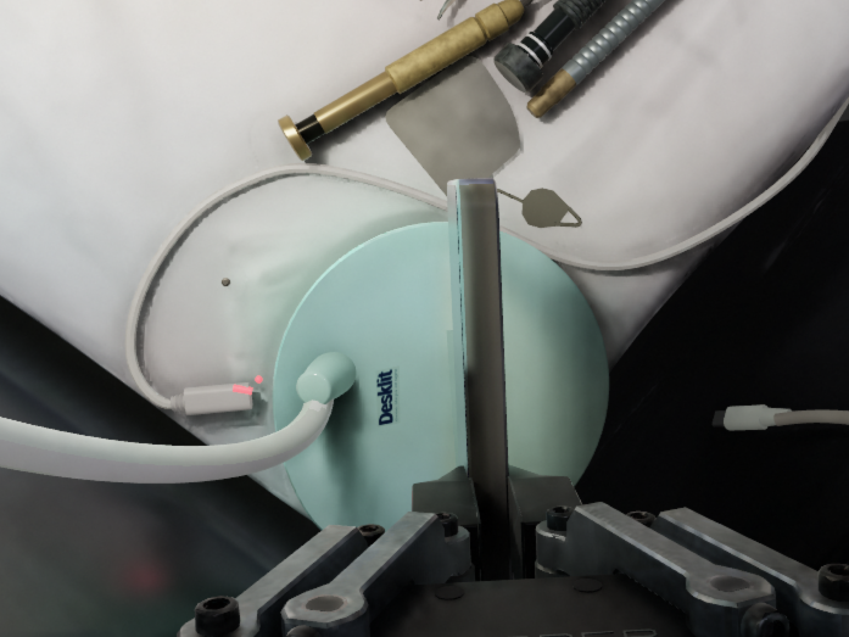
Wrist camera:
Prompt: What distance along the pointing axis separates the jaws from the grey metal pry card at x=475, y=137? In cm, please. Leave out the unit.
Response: 10.9

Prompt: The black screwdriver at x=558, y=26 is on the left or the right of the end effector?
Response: right

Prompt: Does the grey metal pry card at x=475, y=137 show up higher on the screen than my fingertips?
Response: yes

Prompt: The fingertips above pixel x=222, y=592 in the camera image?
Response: yes

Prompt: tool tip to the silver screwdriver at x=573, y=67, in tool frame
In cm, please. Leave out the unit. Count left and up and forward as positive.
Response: (-3.8, +11.2, +10.4)

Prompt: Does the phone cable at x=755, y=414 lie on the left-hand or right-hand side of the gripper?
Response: right

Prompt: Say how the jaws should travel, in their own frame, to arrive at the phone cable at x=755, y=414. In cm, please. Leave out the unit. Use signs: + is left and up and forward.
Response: (-10.7, -1.2, +10.7)

